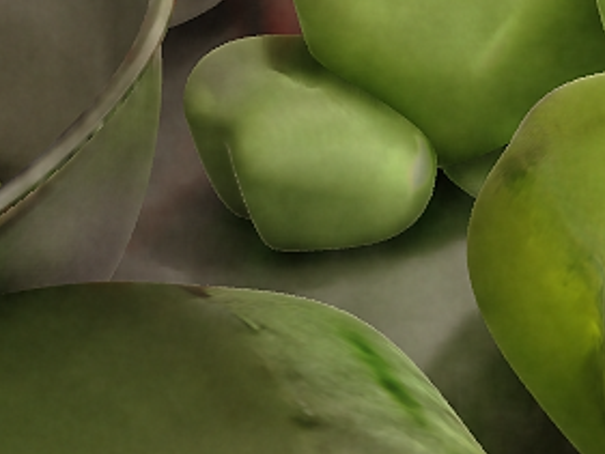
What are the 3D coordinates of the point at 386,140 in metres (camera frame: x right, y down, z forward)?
(0.027, -0.028, 0.525)

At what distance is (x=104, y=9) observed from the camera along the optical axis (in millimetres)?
579

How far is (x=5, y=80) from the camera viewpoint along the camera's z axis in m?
0.62

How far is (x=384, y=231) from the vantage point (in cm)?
53.5

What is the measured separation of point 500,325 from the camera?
1.445ft

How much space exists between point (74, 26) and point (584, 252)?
0.26 m

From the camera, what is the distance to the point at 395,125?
20.84 inches

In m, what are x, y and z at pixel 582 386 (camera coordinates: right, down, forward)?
(0.069, 0.039, 0.396)

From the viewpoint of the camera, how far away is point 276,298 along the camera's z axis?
1.426 ft

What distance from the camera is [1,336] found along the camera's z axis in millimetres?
415

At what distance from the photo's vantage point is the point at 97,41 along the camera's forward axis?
0.59 metres

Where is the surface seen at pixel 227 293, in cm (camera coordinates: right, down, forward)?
(-2.0, 1.8, 43.4)

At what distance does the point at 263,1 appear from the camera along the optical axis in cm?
69.8
